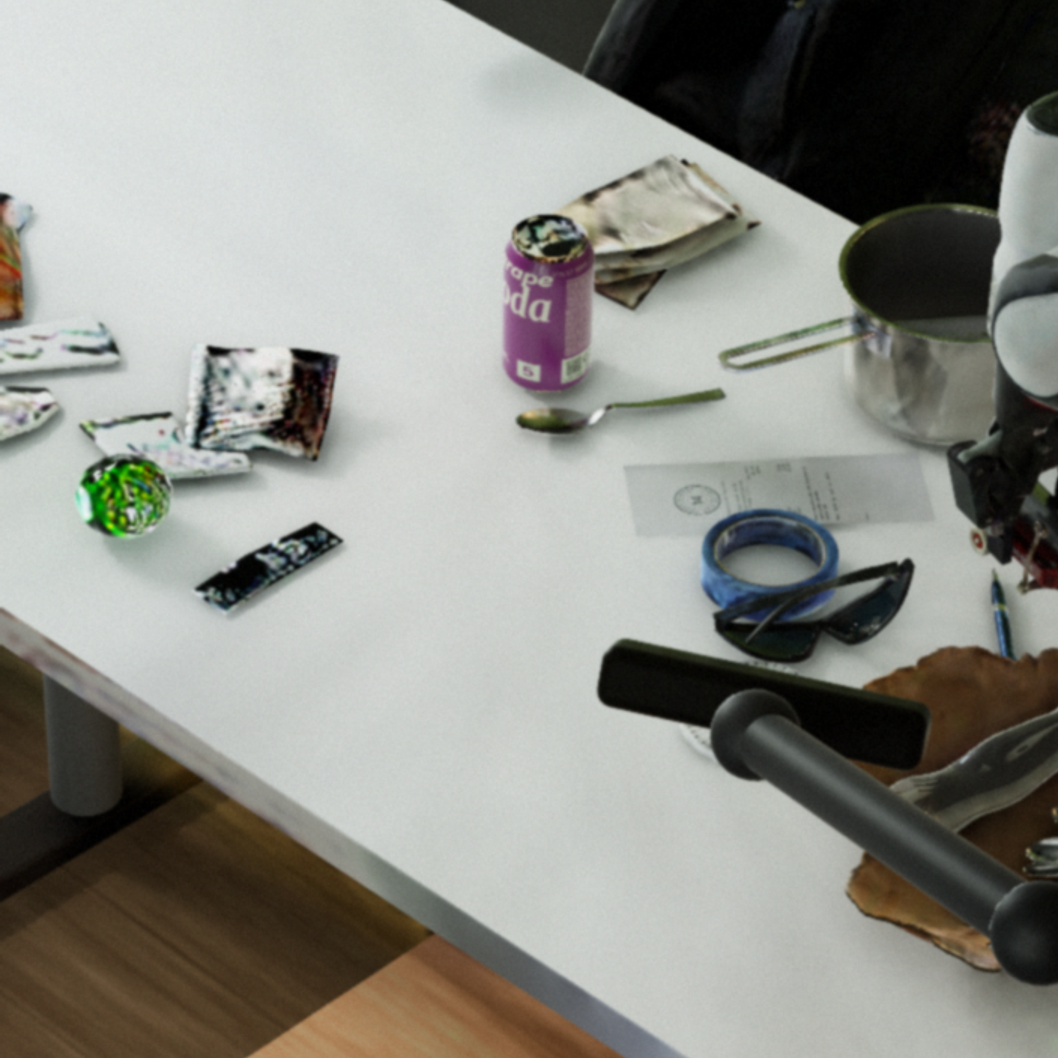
- physical length of the purple soda can at (540, 334): 13 centimeters
- estimated width of the purple soda can at (540, 334): 7 centimeters
